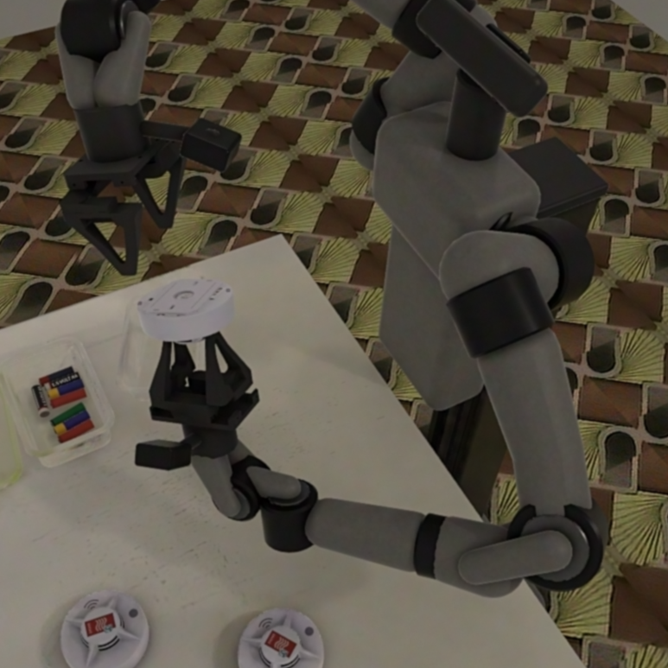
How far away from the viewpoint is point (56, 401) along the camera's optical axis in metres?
1.170

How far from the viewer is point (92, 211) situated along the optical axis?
0.717 metres

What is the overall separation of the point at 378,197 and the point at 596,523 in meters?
0.460

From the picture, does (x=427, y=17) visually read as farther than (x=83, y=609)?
No

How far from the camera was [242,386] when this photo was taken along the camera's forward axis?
2.923 feet

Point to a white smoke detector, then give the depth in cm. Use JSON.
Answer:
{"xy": [194, 333], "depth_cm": 82.5}

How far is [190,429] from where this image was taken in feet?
2.943

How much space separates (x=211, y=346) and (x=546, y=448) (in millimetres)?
338

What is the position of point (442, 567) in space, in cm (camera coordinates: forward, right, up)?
(84.4, 10.6, -22.8)

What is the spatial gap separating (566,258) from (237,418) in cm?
36.7

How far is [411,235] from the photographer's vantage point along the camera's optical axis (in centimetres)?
100.0

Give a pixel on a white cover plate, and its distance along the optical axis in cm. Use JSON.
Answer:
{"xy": [174, 289], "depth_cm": 87.2}

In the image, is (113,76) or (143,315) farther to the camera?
(143,315)

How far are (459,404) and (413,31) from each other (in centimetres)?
65.3

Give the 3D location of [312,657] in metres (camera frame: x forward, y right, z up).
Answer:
(0.954, -0.024, -0.358)

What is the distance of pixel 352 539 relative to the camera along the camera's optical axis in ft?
2.896

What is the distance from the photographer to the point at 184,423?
2.922ft

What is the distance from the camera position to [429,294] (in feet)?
3.555

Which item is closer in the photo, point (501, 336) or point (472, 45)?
point (501, 336)
